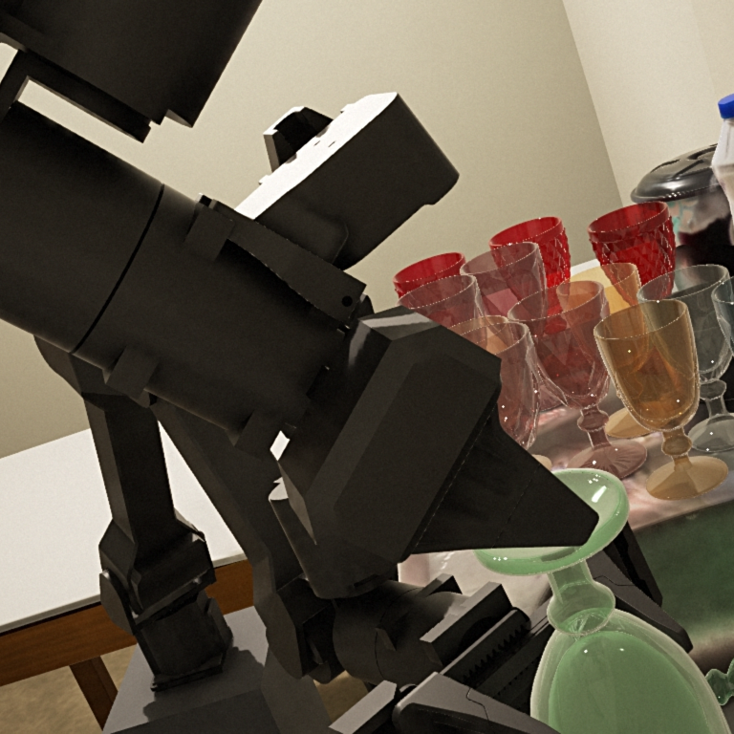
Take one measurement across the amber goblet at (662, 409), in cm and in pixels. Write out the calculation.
Actual span ≈ 16.9 cm
Endpoints: (636, 304), (685, 498)
Span in pixels = √((685 - 636)² + (498 - 304)²) = 200 px
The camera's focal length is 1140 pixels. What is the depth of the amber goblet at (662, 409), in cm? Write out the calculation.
Depth = focal length · actual span / span in pixels = 1140 · 16.9 / 200 = 96.3 cm
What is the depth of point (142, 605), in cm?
89.8
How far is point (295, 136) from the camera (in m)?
0.38
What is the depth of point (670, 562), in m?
0.94
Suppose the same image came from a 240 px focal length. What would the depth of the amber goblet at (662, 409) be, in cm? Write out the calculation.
Depth = focal length · actual span / span in pixels = 240 · 16.9 / 200 = 20.3 cm
